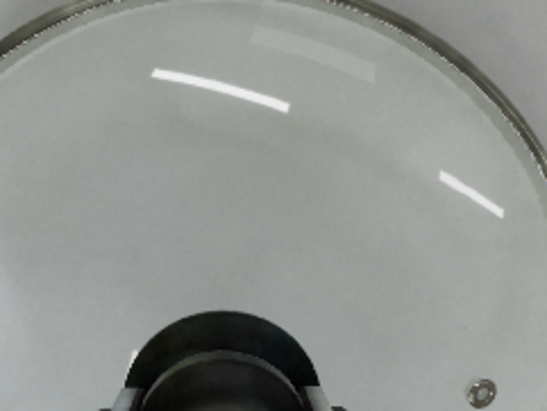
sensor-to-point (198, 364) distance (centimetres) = 12.6
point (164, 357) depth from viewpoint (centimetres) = 14.3
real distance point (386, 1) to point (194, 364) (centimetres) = 15.7
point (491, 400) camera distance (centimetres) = 16.8
